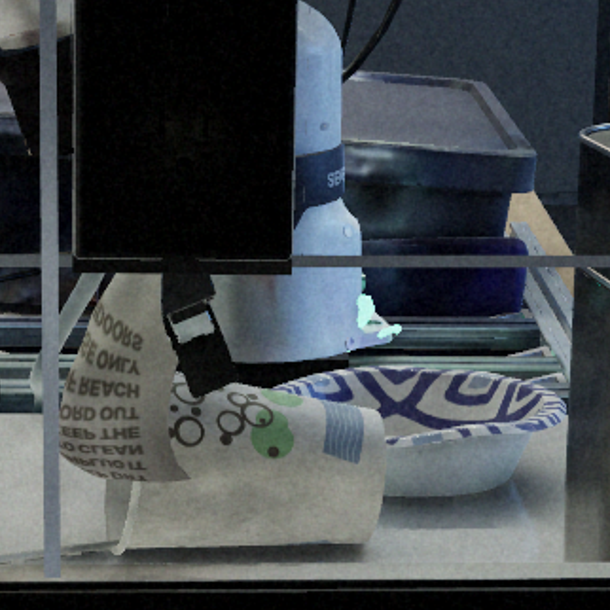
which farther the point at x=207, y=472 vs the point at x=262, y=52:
point at x=207, y=472
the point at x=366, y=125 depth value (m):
2.24
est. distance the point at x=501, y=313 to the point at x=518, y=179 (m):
0.11
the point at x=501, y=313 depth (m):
2.15
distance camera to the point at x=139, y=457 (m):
0.88
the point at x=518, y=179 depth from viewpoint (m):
2.13
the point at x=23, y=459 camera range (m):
1.38
